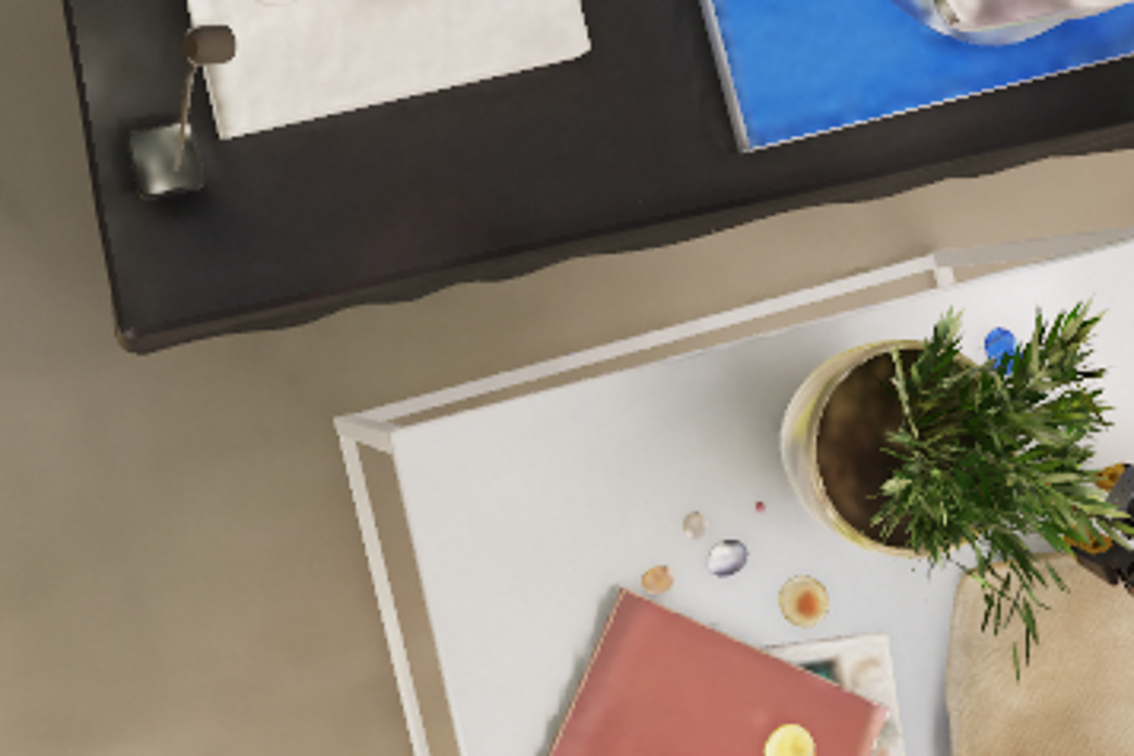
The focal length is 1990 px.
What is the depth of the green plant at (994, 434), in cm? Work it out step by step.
Real size ≈ 26.6 cm
Opposite edges: (888, 555), (1105, 308)
Size in pixels = √((1105 − 888)² + (555 − 308)²) = 329 px
Depth = focal length × real size / size in pixels = 1990 × 26.6 / 329 = 160.9 cm
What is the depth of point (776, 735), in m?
1.75
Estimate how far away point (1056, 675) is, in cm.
176.9
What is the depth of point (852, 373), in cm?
165.5
